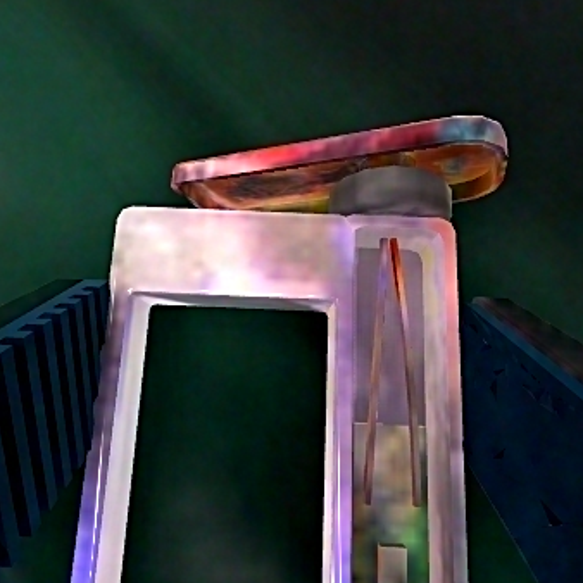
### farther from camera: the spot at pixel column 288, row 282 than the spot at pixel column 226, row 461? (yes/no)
No

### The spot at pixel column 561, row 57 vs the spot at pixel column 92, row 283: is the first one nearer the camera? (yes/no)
No

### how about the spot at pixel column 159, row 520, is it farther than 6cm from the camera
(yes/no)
Yes

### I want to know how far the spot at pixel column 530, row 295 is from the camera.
10.5cm

